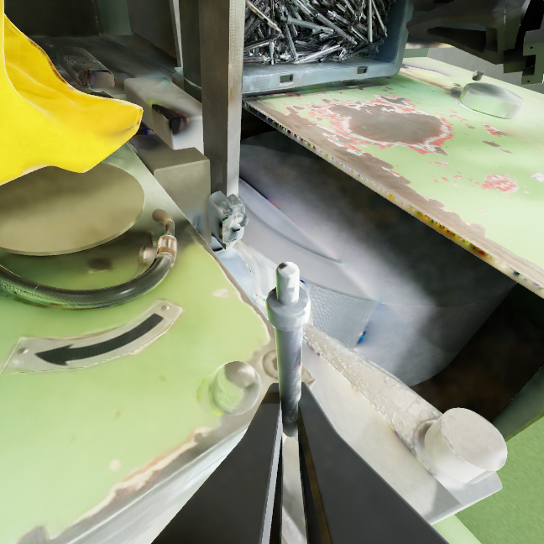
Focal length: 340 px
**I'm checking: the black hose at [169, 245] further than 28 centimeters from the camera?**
no

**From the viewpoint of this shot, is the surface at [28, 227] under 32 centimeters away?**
yes

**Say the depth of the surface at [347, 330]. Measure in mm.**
355 millimeters

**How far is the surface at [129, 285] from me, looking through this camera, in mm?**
183 millimeters

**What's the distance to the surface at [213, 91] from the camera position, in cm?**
26.9 centimeters

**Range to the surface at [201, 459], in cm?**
14.3 centimeters

